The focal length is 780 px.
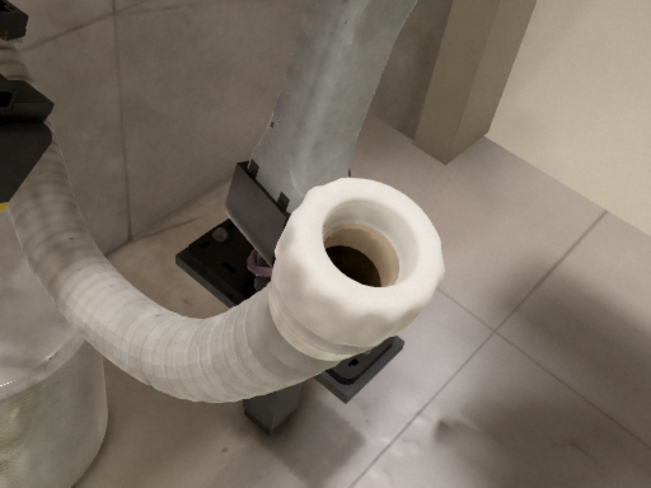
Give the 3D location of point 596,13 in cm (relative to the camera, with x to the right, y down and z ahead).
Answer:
(54.8, -46.6, 156.9)

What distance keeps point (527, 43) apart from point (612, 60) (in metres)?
0.163

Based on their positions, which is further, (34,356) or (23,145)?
(34,356)

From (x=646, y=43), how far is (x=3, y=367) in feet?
4.453

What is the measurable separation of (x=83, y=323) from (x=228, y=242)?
0.335 meters

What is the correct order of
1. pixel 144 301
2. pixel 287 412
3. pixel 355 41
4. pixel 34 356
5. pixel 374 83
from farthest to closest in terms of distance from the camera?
pixel 287 412, pixel 34 356, pixel 374 83, pixel 355 41, pixel 144 301

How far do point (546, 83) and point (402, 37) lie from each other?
373 mm

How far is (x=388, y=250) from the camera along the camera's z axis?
9.37 inches

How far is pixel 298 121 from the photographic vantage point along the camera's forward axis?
52.4 centimetres

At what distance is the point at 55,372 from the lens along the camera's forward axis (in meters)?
0.620

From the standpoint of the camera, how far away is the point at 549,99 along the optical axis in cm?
133.8

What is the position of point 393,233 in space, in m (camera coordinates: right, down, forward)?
(0.021, -0.003, 0.237)

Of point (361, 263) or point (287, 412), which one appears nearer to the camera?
point (361, 263)

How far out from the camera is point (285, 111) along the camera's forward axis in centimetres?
53.2

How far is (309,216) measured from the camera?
220 millimetres

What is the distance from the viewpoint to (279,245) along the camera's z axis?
23.1 centimetres

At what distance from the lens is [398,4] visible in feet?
1.562

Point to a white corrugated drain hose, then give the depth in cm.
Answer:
[345, 299], 21.0 cm
